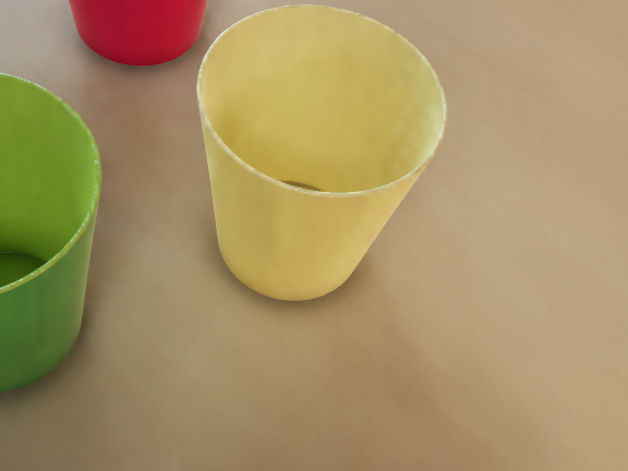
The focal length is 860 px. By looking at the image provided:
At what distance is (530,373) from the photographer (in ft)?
1.013

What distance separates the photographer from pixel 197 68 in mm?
363

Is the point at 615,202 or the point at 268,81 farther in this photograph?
the point at 615,202

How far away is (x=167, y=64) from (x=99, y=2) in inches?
1.77

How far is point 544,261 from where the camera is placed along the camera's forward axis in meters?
0.337

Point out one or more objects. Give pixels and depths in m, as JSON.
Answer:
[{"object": "yellow plastic cup", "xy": [365, 104], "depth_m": 0.297}]

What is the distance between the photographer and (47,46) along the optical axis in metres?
0.357

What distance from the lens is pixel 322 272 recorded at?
0.287m

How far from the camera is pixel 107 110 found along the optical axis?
344mm

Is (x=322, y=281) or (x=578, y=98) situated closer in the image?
(x=322, y=281)

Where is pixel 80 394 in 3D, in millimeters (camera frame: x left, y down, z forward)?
(76, 51, 279)

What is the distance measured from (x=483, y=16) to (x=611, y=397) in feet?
0.624

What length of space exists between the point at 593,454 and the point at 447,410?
0.051 meters

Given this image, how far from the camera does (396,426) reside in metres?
0.290

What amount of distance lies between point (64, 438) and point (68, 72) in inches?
6.11

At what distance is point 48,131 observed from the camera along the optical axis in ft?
0.822

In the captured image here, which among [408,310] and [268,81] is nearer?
[268,81]

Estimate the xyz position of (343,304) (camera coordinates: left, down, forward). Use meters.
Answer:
(-0.011, 0.025, 0.312)
